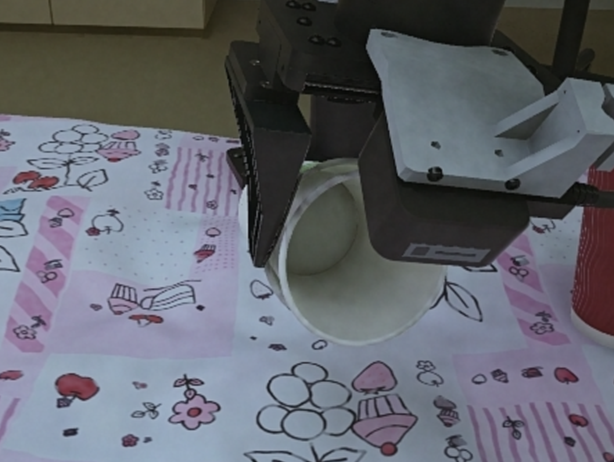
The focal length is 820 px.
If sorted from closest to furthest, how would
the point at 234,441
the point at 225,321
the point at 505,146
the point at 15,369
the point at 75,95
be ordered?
the point at 505,146 → the point at 234,441 → the point at 15,369 → the point at 225,321 → the point at 75,95

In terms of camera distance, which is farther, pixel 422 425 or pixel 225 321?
pixel 225 321

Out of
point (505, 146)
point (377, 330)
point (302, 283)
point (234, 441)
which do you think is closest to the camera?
point (505, 146)

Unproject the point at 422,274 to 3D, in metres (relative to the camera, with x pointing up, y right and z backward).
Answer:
(-0.018, 0.049, -0.353)

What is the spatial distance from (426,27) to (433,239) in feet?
0.262

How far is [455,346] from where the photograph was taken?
1.752ft

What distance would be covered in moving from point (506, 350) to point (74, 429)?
27.1cm

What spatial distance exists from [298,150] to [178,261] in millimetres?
335

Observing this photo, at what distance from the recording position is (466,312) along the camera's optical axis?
563 mm

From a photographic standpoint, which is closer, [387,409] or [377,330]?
[377,330]

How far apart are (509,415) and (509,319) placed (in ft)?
0.310

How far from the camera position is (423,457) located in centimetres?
43.9

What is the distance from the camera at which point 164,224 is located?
631 millimetres

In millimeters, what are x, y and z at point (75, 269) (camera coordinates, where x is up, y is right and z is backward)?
(-27, -163, -575)

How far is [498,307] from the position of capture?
1.867 feet

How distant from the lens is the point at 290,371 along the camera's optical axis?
503 mm

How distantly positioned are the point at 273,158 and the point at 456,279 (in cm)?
32.6

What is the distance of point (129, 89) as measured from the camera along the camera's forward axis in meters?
2.113

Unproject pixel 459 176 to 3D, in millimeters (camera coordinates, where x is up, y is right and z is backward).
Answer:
(15, 42, -230)

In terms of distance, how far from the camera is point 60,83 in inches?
83.98

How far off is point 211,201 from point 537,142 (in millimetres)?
452

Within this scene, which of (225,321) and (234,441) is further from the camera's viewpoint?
(225,321)

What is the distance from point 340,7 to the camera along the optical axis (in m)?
0.294
